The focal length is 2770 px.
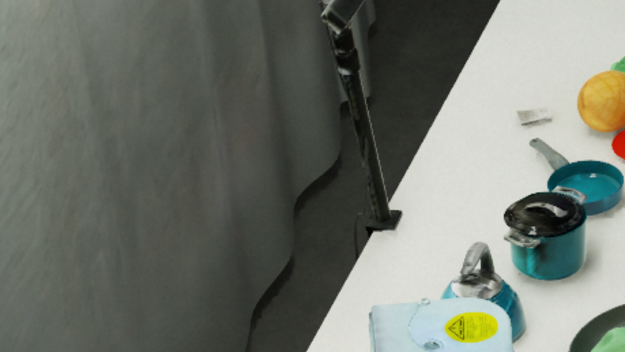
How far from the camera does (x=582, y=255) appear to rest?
3.929 m

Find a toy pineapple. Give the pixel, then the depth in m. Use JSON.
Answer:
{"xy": [602, 97], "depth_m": 4.179}

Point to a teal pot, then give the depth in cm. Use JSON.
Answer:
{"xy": [546, 251], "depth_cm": 389.0}

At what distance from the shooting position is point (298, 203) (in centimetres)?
553.5

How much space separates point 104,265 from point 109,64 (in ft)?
1.033

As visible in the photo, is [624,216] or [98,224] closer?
[624,216]

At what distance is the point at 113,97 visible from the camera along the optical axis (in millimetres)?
4367

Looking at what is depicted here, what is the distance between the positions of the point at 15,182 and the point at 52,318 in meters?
0.261

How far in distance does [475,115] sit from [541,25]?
27.4 centimetres

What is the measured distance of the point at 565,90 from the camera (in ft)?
14.225

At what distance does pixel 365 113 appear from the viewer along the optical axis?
3.988 meters

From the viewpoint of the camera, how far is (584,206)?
4031 mm

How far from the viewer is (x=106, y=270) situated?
4.372 meters

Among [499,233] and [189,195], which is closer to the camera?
[499,233]

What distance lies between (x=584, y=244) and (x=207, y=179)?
41.72 inches

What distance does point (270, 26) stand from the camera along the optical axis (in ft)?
17.207

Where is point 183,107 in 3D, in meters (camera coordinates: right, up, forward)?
(-0.218, 0.116, 4.678)

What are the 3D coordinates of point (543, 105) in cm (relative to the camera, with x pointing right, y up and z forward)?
(36.0, 10.9, 430.8)

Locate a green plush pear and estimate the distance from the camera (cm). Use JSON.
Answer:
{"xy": [622, 349], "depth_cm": 368.8}

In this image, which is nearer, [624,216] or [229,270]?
[624,216]
